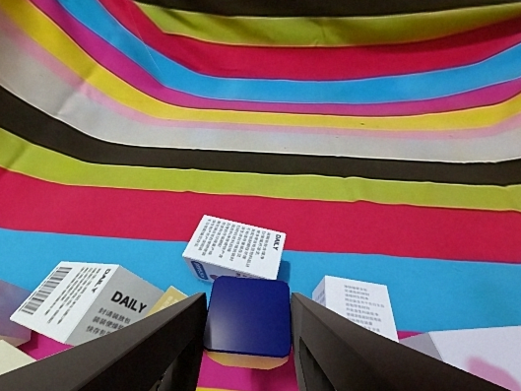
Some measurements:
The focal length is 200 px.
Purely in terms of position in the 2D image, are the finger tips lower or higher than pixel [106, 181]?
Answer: lower
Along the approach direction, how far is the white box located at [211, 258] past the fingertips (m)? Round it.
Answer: 0.07
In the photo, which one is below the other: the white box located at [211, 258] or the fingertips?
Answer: the fingertips
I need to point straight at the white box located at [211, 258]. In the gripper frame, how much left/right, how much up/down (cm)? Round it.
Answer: left 3; down 1
